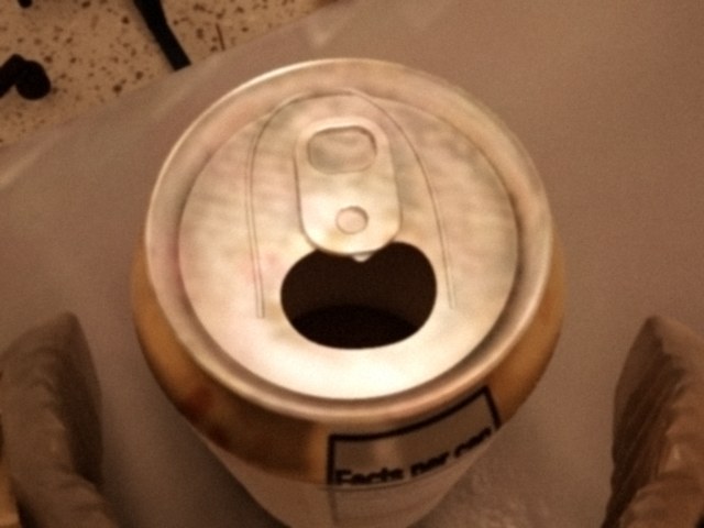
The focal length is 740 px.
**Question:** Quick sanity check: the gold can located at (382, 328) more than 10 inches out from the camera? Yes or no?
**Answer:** No

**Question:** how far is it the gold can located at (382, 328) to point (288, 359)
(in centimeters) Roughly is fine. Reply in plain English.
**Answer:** Straight-line distance, the gold can located at (382, 328) to point (288, 359): 12 centimeters.

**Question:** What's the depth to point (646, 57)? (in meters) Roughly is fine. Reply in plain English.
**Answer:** Point (646, 57) lies at roughly 0.27 meters from the camera.

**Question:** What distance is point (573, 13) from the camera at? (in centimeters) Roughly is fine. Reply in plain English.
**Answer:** The z-distance from the camera to point (573, 13) is 27 centimeters.

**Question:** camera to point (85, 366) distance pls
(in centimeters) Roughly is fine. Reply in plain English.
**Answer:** The estimated depth of point (85, 366) from the camera is 14 centimeters.

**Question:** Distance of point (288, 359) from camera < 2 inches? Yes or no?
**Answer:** No

